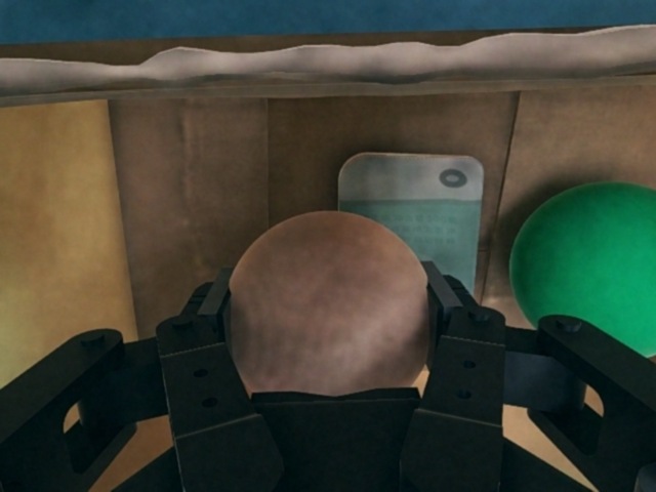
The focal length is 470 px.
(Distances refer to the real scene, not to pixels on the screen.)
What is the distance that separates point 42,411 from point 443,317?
0.09 metres

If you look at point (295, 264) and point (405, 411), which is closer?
point (405, 411)

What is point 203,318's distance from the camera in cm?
11.3

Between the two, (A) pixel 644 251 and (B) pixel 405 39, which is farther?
(A) pixel 644 251

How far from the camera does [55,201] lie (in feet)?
0.49

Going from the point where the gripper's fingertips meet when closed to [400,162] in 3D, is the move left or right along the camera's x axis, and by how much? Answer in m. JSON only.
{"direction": "right", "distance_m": 0.027}

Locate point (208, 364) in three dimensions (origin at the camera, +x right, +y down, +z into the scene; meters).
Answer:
(-0.021, 0.021, 0.085)

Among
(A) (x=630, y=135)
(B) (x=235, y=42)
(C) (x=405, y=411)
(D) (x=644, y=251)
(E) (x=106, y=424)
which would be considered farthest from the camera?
(A) (x=630, y=135)

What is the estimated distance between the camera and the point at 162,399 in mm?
108

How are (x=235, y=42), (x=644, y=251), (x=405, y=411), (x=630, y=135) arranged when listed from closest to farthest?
(x=235, y=42) < (x=405, y=411) < (x=644, y=251) < (x=630, y=135)

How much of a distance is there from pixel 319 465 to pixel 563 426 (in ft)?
0.21

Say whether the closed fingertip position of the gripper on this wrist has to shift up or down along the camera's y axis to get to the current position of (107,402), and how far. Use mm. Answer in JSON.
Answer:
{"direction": "down", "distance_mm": 18}

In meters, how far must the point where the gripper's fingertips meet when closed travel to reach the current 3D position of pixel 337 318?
0.04

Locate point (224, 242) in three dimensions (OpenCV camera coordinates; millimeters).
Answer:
(-42, -1, 194)

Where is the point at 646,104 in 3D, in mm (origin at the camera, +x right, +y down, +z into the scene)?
(121, -54, 179)

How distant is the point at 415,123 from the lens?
0.18 m

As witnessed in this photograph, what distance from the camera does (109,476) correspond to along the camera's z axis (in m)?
0.16

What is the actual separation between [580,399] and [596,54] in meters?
0.10

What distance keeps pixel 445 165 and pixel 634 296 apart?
7.5 centimetres

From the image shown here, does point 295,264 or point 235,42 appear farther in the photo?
point 295,264

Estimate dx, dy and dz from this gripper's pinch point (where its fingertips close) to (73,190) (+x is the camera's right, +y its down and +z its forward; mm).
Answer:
(-86, -35, 6)

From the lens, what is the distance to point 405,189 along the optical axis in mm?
179

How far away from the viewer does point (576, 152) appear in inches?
7.25

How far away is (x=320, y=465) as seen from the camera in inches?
2.73

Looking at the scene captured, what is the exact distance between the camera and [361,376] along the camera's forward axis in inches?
4.56

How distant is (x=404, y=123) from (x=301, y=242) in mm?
84

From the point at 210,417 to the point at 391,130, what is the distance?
0.14 m
